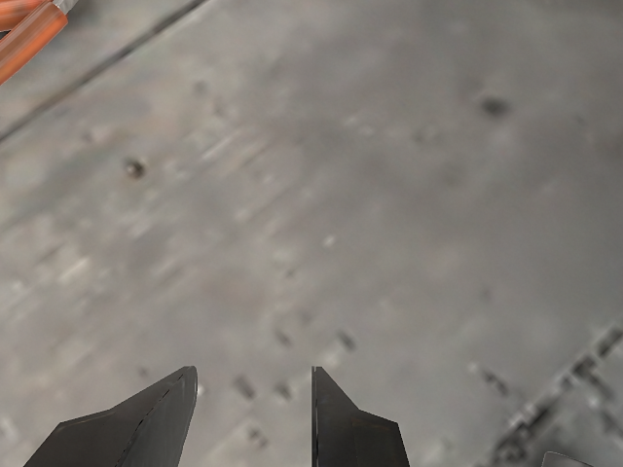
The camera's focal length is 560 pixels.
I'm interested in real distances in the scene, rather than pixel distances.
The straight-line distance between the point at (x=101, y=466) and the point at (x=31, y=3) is 187 mm.
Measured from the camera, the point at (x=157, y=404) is 86 mm away.
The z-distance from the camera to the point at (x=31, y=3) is 200 mm.
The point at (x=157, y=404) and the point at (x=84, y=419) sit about 11 mm from each other.
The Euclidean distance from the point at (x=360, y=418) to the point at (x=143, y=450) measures 30 mm.
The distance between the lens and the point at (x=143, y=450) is 77 mm.
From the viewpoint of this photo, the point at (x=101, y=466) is 68 mm away.
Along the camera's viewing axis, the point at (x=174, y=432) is 94 mm out.
